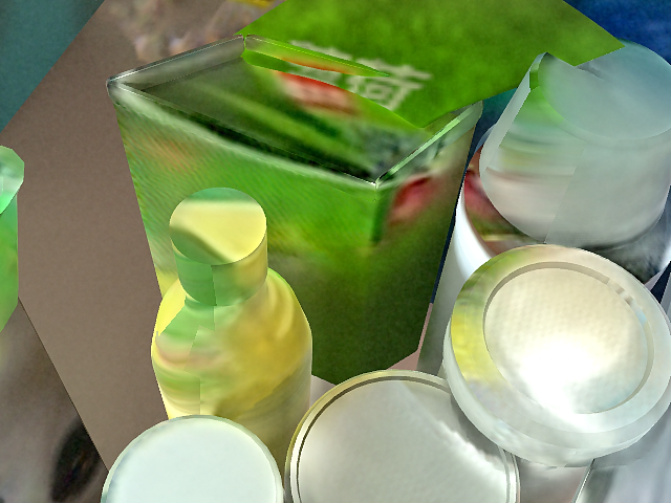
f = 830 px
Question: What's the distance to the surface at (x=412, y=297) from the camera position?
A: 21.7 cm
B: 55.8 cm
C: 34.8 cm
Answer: C

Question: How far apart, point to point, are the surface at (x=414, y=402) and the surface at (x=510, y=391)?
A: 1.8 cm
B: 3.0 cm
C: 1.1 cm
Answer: B

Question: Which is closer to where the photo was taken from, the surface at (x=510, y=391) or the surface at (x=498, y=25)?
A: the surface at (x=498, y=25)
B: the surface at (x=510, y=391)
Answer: B

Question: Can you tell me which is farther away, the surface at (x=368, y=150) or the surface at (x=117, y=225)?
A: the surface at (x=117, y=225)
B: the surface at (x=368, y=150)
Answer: A

